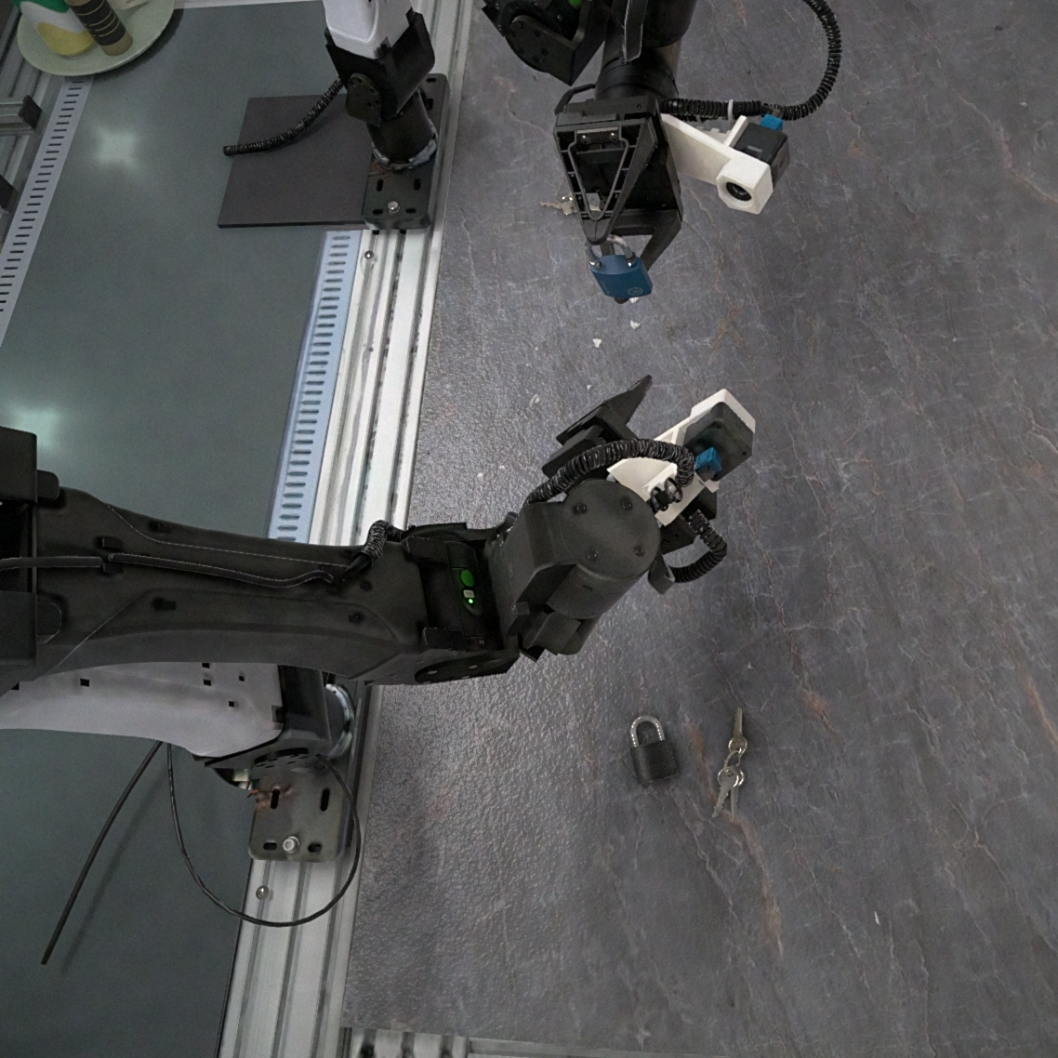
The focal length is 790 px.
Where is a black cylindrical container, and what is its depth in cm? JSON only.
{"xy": [103, 22], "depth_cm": 92.0}
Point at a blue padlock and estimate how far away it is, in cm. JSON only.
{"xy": [627, 272], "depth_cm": 54.8}
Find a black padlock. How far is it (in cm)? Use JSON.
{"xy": [659, 760], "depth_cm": 62.0}
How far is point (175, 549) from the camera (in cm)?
31.9
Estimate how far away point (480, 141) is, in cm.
87.7
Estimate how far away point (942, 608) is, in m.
0.654
